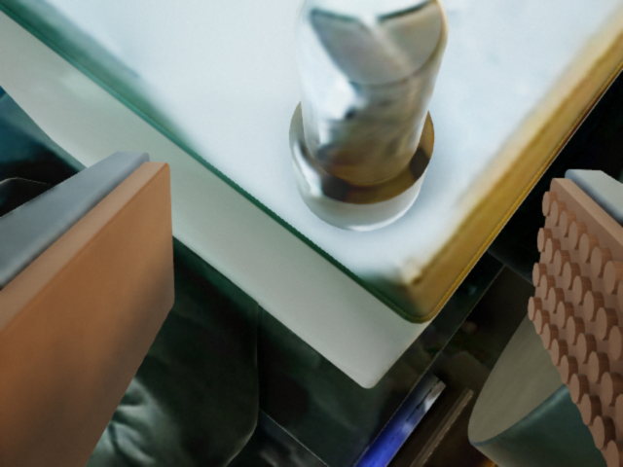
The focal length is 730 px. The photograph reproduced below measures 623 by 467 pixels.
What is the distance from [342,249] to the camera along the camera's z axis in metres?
0.158

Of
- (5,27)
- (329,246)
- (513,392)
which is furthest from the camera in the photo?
(513,392)

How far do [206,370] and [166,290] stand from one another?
0.274m

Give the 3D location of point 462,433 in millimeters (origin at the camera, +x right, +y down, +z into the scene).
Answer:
(86, 113, 415)

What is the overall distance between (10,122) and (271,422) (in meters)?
0.229

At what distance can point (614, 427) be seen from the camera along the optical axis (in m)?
0.069

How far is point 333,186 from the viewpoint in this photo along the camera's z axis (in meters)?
0.139

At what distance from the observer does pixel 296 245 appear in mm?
169

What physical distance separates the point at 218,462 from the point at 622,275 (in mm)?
315

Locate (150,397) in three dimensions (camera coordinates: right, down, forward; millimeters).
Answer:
(-77, 79, 351)

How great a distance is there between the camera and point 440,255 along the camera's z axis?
15.7 centimetres

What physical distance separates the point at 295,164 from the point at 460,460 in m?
0.315

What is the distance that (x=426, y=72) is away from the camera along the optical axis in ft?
0.336

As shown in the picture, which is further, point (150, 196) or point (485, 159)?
point (485, 159)

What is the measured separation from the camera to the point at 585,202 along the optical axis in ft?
0.269

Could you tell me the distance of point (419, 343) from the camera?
1.250 feet

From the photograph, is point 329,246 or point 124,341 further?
point 329,246

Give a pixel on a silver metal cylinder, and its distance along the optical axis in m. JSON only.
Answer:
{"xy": [350, 92], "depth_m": 0.102}
